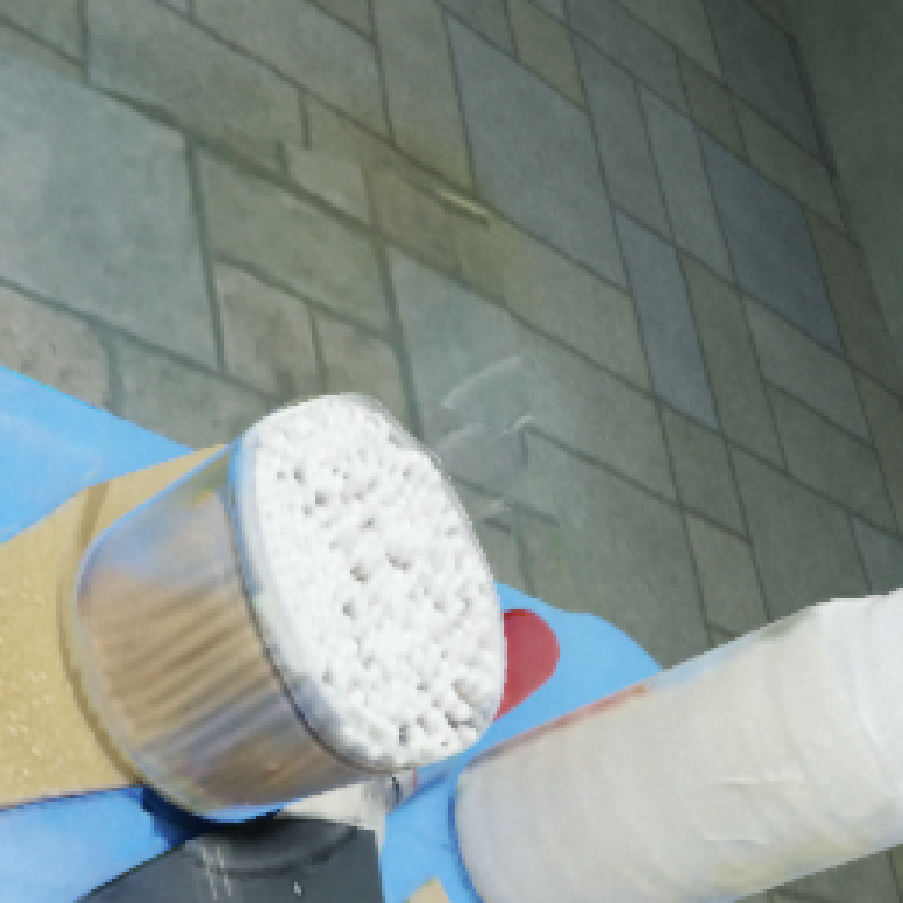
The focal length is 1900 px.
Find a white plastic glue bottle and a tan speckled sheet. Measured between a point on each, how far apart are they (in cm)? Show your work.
White plastic glue bottle: pixel (649, 789), depth: about 52.3 cm
Tan speckled sheet: pixel (5, 715), depth: about 45.6 cm
Offset across the image: about 17.3 cm
Depth offset = 52.3 - 45.6 = 6.7 cm
Distance = sqrt(offset across the image^2 + depth offset^2) = sqrt(17.3^2 + 6.7^2) = 18.6 cm
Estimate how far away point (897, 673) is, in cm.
48.3
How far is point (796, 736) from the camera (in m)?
0.496
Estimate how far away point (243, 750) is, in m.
0.455
